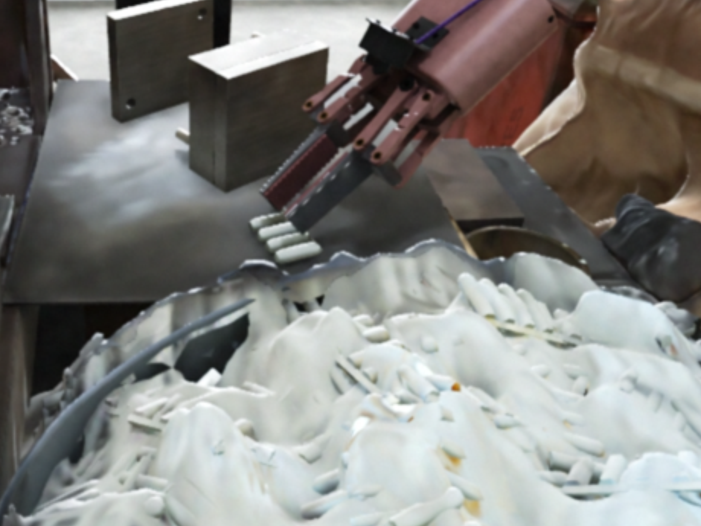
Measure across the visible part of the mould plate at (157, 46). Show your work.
Real size ~ 9.3 cm
Edges: (158, 1), (165, 109)
Apparent size = sqrt((165 - 158)**2 + (109 - 1)**2) = 108 px
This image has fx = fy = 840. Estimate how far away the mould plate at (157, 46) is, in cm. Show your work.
Distance from the camera = focal length * real size / apparent size = 840 * 9.3 / 108 = 72.3 cm
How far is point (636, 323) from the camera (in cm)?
41.7
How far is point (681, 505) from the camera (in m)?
0.307
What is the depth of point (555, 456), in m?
0.348
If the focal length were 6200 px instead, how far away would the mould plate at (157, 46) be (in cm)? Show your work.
Distance from the camera = focal length * real size / apparent size = 6200 * 9.3 / 108 = 533.9 cm
